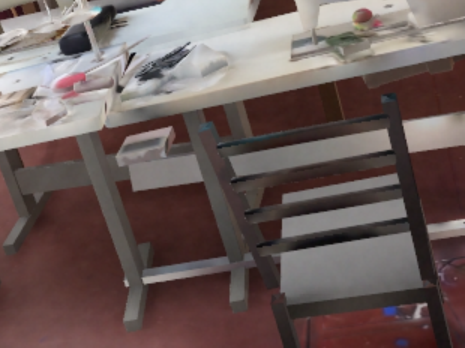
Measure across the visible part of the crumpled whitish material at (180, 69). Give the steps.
Real size ≈ 31.0 cm
Edge pixels: (120, 98), (218, 52)
Size in the image = √((218 - 120)² + (98 - 52)²) = 108 px
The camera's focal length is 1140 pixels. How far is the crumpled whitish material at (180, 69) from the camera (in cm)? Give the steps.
Distance from the camera = focal length · real size / size in the image = 1140 · 31.0 / 108 = 327.2 cm
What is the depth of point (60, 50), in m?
3.649
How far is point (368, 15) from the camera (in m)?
3.145
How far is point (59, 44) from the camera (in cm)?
363.9
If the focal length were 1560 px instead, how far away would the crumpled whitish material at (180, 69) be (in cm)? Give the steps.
Distance from the camera = focal length · real size / size in the image = 1560 · 31.0 / 108 = 447.8 cm
